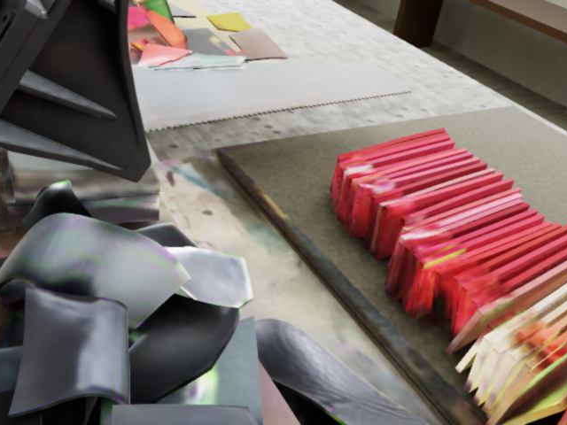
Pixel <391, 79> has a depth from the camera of 43.3 centimetres.
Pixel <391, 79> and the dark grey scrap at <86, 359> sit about 33.6 centimetres from each other.
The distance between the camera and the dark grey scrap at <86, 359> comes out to 16.6 centimetres.
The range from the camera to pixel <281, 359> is 25.2 centimetres.
